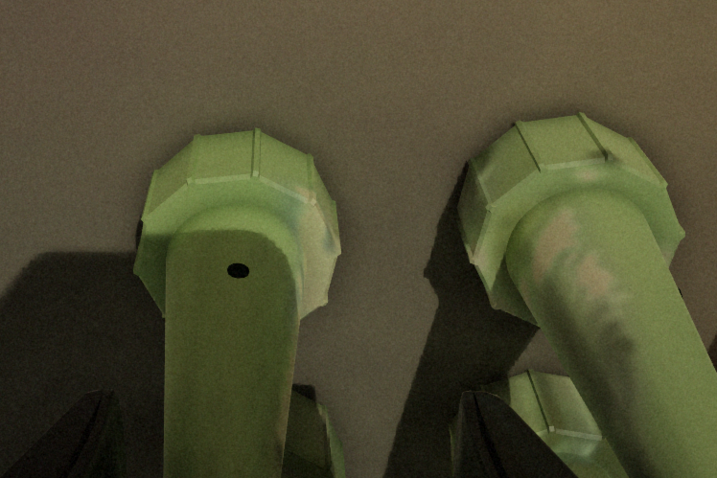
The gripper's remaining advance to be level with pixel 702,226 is 6 cm.
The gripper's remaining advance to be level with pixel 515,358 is 6 cm.
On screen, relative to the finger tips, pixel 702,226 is higher.
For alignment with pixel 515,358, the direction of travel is right.
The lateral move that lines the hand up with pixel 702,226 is 7 cm to the right.
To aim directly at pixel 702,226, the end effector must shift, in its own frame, down.
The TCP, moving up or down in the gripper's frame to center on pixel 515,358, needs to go 4 cm down.
